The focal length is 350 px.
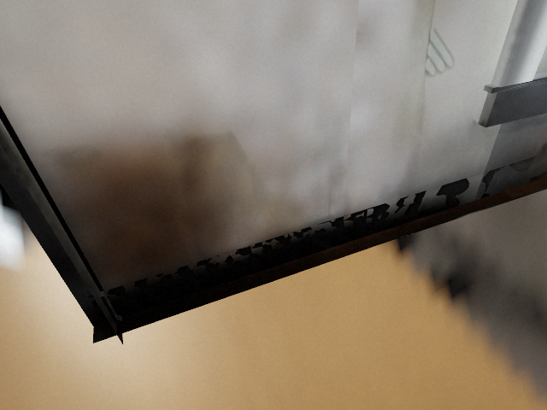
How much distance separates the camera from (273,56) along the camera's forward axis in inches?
39.81

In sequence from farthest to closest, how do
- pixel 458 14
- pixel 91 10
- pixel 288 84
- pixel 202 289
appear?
pixel 202 289 > pixel 458 14 > pixel 288 84 > pixel 91 10

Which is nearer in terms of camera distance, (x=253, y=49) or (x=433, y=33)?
(x=253, y=49)

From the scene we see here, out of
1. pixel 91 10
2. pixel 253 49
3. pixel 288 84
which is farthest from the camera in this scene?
pixel 288 84

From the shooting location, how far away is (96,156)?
0.993m

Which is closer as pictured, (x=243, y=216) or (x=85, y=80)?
(x=85, y=80)

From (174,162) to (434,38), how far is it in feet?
3.090

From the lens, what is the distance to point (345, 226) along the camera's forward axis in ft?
5.045

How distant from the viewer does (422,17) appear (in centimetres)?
110.8

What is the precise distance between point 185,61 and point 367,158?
76.0 cm

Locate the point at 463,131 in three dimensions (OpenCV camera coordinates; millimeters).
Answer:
(790, -304, 1465)

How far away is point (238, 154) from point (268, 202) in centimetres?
24.6

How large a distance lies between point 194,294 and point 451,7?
1.373 metres

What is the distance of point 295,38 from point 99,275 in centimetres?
101.0

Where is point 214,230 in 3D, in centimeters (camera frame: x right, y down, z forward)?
(-21.9, 9.3, 129.1)

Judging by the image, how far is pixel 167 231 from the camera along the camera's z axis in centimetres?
122.0

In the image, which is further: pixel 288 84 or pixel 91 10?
pixel 288 84

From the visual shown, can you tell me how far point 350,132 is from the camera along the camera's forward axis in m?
1.262

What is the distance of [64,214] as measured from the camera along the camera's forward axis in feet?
3.463

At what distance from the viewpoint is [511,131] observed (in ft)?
5.150

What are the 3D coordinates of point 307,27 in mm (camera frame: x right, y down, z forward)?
(96, -504, 999)

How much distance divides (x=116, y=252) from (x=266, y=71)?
774mm

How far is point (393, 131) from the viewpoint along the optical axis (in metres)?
1.330
